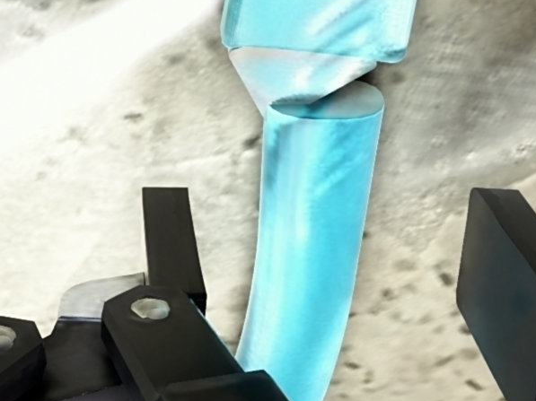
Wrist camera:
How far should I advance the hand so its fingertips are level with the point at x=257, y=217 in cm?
Around 2.1 cm
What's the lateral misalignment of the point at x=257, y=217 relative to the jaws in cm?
Left: 0.8 cm
